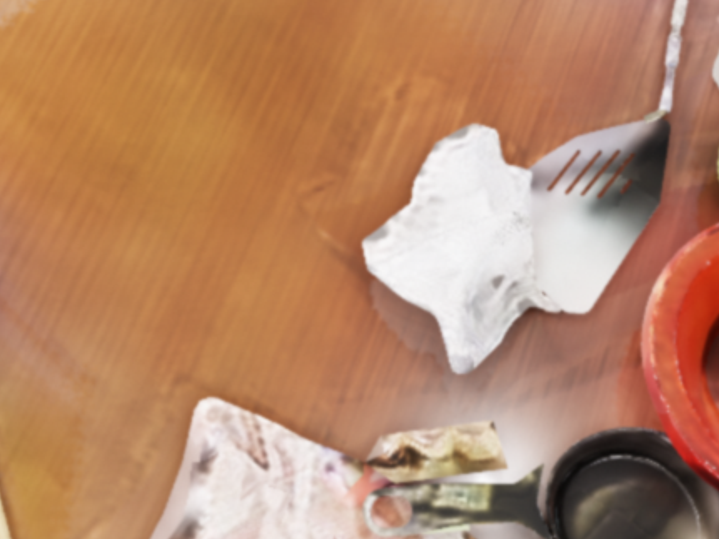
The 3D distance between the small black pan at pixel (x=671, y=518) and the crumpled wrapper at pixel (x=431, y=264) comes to 17.5 cm.
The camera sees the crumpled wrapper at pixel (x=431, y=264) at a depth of 62.9 cm.
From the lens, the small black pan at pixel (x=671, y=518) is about 60.7 cm away.
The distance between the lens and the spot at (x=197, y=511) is 60.0 cm.
